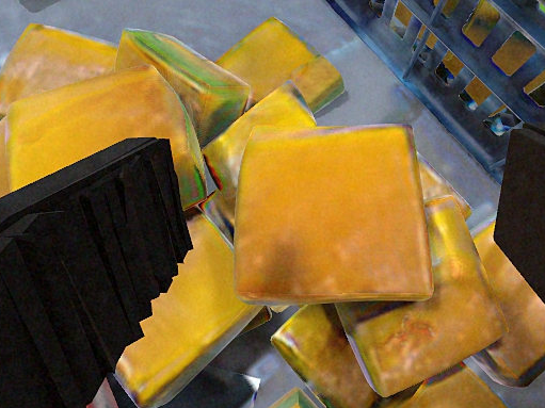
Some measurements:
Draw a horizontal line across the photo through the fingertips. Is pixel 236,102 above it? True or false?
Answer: True
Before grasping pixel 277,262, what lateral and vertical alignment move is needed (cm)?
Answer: 2.2cm left, then 4.6cm down
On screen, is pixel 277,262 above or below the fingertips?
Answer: Below
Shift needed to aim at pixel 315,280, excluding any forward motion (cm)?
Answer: 0.7cm left, then 5.0cm down
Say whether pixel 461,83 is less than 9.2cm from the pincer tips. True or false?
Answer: False
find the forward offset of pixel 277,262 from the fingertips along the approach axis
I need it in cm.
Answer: About 4.0cm
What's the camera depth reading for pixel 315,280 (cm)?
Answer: About 13.4cm
